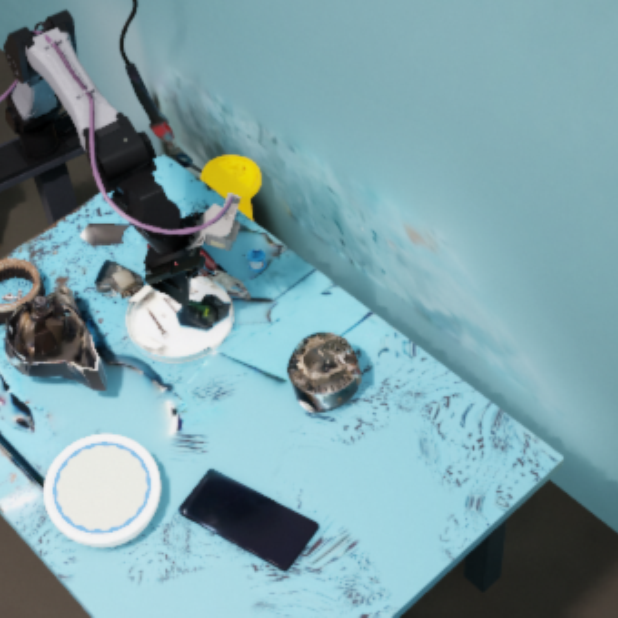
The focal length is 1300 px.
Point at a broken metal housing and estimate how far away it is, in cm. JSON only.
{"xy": [35, 337], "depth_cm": 192.2}
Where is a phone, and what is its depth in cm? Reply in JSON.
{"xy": [275, 520], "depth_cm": 179.0}
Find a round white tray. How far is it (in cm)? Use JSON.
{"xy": [200, 346], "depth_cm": 200.1}
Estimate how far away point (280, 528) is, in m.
1.782
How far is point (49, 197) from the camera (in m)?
2.357
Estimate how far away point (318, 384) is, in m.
1.906
